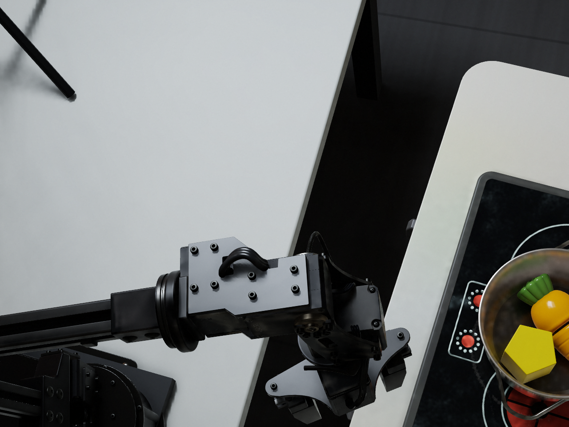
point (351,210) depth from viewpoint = 142 centimeters.
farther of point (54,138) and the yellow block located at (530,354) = Point (54,138).
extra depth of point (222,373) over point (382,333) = 37 centimeters.
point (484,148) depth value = 82 centimeters.
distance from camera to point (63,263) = 96 centimeters.
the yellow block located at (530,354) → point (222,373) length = 32 centimeters.
